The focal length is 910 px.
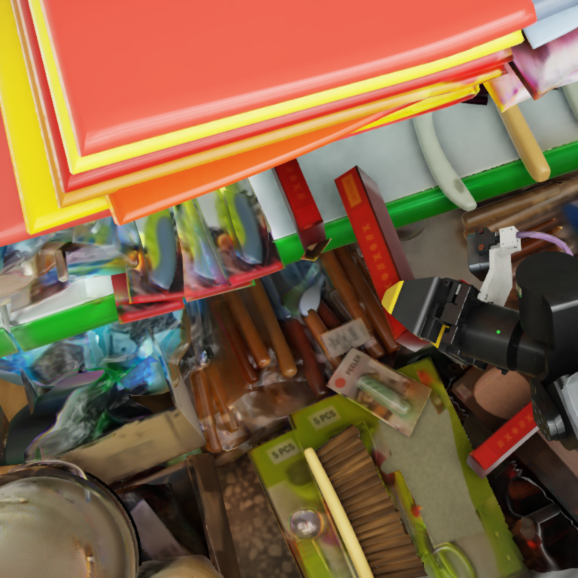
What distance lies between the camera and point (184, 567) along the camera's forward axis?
117.0 cm

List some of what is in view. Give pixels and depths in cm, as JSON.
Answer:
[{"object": "long red box", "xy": [376, 237], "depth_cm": 95.1}, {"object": "peeler pack", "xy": [372, 375], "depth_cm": 126.6}, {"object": "green kitchen tool pack", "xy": [297, 509], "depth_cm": 121.8}]

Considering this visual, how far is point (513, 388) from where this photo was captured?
1242 millimetres

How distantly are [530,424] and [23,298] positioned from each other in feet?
2.130

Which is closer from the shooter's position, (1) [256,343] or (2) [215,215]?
(2) [215,215]

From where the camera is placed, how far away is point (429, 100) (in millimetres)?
775

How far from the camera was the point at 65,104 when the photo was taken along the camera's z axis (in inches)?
27.94

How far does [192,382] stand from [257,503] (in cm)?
25.4

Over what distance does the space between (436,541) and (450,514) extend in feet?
0.131

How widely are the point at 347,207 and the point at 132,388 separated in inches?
16.41

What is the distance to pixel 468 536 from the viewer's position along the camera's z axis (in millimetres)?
1169

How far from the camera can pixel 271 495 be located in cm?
123.0

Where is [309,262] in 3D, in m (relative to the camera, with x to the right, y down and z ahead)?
(0.031, -0.041, 1.376)

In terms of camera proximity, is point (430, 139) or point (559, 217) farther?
point (559, 217)

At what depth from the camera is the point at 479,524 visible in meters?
1.174

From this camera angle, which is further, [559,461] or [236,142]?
[559,461]

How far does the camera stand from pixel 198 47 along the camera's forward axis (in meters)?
0.704

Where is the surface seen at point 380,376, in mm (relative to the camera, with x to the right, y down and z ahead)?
(127, 122, 1264)
